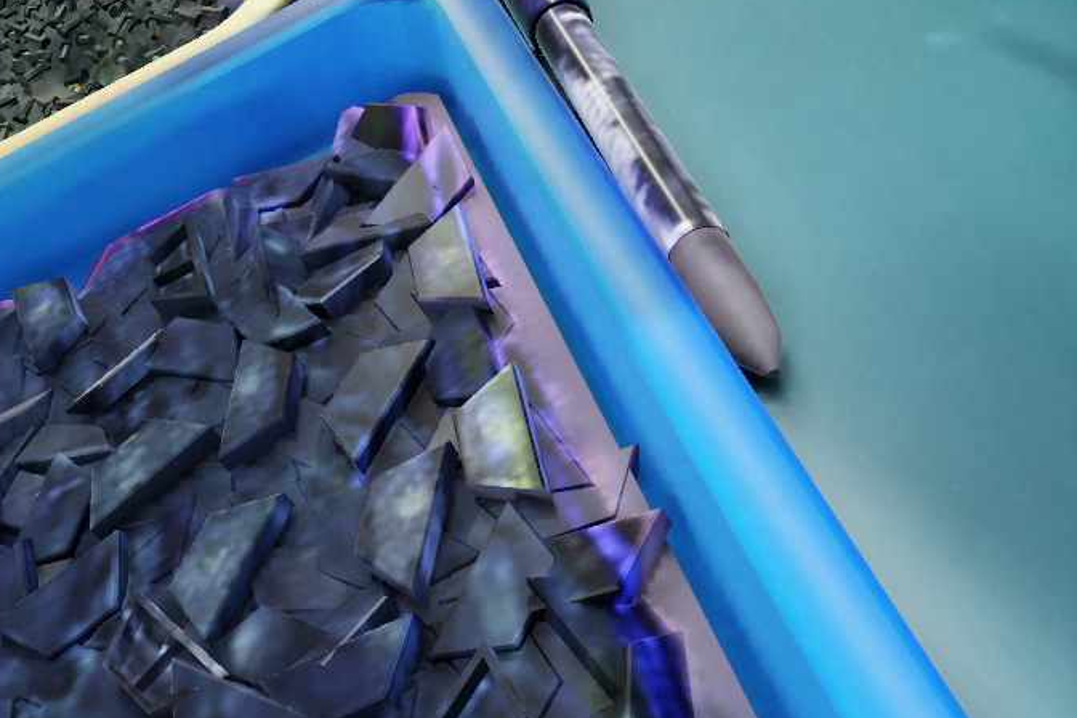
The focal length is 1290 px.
- physical length of the dark angular chip at pixel (236, 566): 0.8 inches
